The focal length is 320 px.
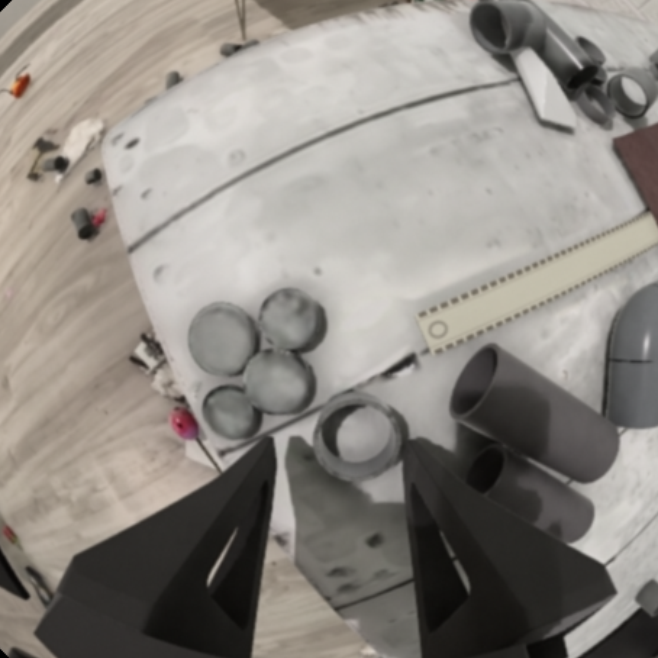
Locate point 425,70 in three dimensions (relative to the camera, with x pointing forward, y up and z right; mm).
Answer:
(119, 128, 46)

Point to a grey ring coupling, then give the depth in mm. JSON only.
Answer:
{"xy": [360, 474], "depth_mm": 103}

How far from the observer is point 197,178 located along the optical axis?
12.2 cm

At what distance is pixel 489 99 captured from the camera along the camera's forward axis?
0.117 metres

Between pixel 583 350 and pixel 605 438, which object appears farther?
pixel 583 350

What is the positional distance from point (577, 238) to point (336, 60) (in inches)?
5.64

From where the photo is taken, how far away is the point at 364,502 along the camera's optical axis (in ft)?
0.377

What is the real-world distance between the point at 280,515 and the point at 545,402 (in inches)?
4.26

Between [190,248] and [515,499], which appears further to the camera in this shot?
[190,248]

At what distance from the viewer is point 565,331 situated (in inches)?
4.43

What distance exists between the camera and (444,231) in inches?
4.58

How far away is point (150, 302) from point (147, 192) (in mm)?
52

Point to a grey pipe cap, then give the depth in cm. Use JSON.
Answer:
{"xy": [281, 389], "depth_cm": 11.1}

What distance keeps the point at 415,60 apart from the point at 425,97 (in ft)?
0.094

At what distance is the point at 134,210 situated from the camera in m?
0.123

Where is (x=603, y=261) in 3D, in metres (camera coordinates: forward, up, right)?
(0.109, 0.032, 0.127)

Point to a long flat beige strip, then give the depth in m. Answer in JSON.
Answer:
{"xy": [532, 280], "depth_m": 0.111}

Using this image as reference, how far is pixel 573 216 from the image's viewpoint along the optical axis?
0.372 ft

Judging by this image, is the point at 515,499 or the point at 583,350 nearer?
the point at 515,499

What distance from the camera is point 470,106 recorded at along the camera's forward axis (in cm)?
11.7
